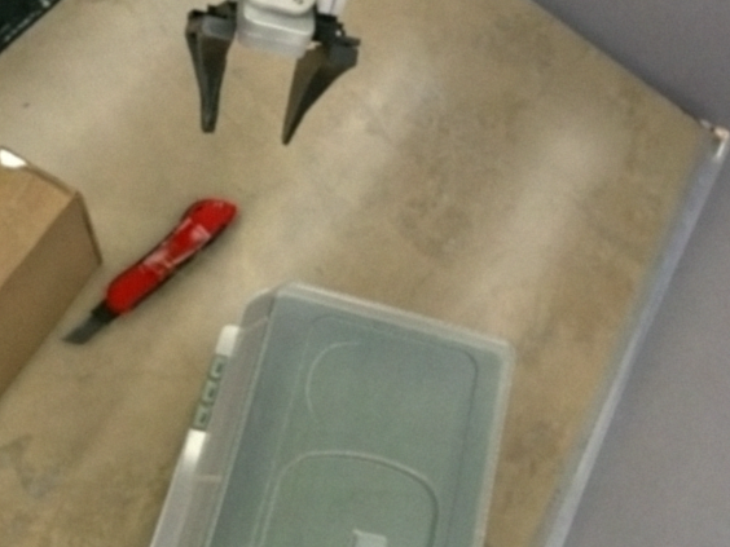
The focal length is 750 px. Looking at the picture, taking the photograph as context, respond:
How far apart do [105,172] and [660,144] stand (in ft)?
2.175

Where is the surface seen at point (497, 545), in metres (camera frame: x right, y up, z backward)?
(0.136, -0.268, -0.749)

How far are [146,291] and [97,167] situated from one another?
0.452 feet

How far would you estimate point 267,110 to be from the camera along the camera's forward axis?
2.684 ft

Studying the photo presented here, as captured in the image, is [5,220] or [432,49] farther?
[432,49]

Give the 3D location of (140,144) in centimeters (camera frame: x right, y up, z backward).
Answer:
(-21.6, 13.2, -77.8)

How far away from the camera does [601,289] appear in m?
0.852

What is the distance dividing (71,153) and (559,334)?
1.753 ft

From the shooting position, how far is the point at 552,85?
91.5cm

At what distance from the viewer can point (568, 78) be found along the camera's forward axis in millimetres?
924

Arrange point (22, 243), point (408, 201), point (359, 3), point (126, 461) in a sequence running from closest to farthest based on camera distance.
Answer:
1. point (22, 243)
2. point (126, 461)
3. point (408, 201)
4. point (359, 3)

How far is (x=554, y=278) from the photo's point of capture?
2.762ft

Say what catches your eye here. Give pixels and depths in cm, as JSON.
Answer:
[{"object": "red box cutter knife", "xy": [122, 295], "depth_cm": 72.0}]

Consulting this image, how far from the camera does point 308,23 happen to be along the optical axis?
460 millimetres

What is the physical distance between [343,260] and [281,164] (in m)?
0.122

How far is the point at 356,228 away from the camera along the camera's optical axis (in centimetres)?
80.5

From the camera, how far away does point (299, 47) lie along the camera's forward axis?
465 millimetres

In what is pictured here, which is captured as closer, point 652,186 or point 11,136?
point 11,136
